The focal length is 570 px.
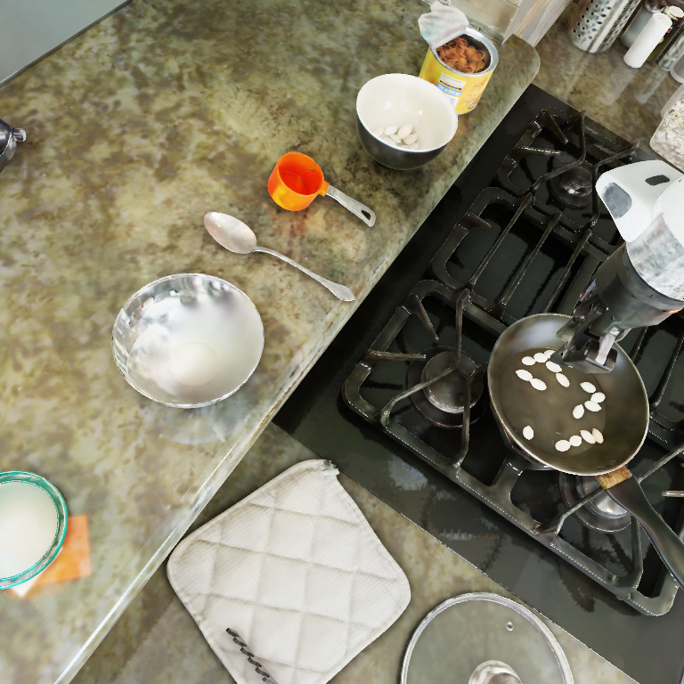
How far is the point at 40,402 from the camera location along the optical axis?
1.627 ft

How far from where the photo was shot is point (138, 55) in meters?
0.680

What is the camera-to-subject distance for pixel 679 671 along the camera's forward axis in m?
0.651

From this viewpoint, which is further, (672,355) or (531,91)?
(531,91)

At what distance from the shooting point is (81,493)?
0.471 m

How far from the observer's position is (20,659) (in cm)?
41.8

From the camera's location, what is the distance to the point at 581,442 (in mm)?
684

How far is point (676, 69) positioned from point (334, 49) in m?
0.777

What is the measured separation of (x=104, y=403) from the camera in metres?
0.505

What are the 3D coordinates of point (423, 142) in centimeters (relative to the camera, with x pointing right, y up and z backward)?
(9.6, 23.5, -67.7)

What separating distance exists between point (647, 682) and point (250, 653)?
0.444m

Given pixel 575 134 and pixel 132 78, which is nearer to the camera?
pixel 132 78

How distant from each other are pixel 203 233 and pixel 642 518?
1.814ft

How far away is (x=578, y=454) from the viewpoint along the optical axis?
0.678 metres

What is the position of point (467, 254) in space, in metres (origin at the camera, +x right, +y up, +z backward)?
(0.186, 0.130, -0.852)

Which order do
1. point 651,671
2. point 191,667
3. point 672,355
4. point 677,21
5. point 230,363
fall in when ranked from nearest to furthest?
1. point 230,363
2. point 191,667
3. point 651,671
4. point 672,355
5. point 677,21

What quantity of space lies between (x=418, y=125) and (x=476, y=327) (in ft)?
0.927
